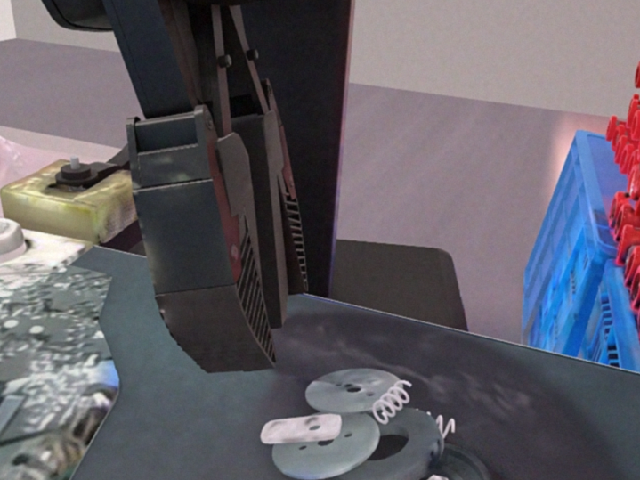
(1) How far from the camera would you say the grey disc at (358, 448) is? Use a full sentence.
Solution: Along the camera's viewing axis, the grey disc at (358, 448) is 0.240m out.
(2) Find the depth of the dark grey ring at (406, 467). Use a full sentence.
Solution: The dark grey ring at (406, 467) sits 0.224m from the camera.
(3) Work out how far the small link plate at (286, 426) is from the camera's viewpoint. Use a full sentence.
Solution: The image puts the small link plate at (286, 426) at a depth of 0.262m.
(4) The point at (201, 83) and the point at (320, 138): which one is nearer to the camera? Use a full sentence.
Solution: Between the point at (201, 83) and the point at (320, 138), the lens is nearest to the point at (201, 83).
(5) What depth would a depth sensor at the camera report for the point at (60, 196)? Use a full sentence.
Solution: In camera coordinates, the point at (60, 196) has a depth of 0.411m.
